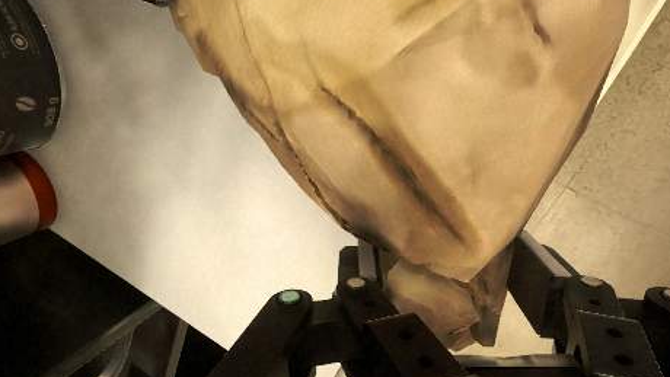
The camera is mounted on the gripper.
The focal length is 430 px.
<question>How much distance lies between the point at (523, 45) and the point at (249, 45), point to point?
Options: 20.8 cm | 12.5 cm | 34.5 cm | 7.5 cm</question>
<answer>7.5 cm</answer>
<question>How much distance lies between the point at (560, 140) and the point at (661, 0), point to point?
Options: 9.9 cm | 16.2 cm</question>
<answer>16.2 cm</answer>
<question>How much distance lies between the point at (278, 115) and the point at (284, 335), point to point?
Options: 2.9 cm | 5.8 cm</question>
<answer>5.8 cm</answer>
